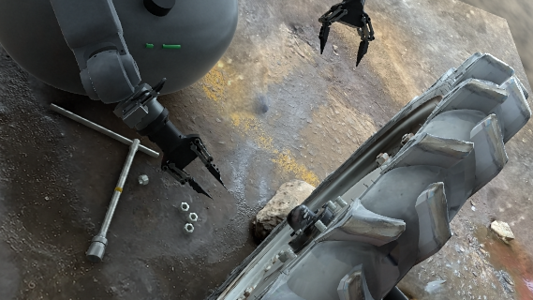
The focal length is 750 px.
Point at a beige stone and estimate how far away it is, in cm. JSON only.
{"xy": [502, 230], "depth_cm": 246.0}
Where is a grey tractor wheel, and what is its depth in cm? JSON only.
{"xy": [316, 270], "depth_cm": 92.4}
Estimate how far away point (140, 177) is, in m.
1.65
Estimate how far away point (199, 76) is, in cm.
174.2
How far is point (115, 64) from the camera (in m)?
1.32
